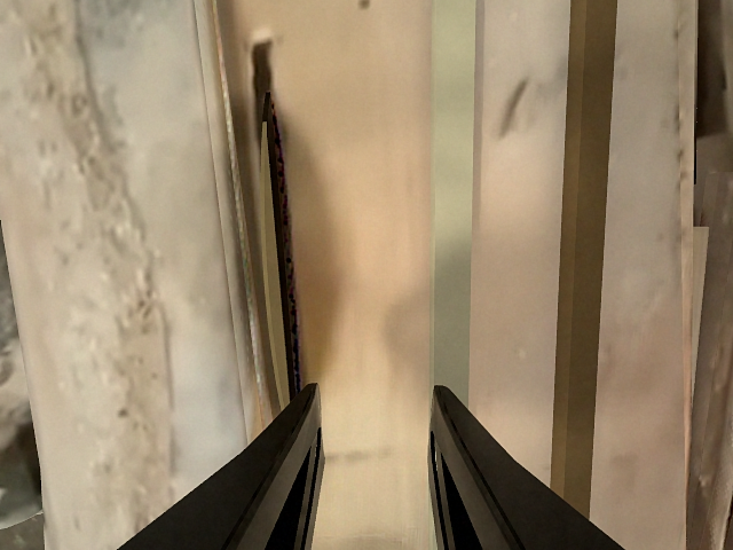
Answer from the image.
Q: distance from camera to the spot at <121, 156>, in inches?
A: ~4.6 in
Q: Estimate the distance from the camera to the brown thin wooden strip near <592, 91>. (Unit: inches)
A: ~4.6 in
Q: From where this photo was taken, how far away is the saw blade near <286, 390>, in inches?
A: ~4.9 in
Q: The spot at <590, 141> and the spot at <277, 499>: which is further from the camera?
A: the spot at <590, 141>
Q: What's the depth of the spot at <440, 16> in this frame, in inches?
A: ~4.5 in
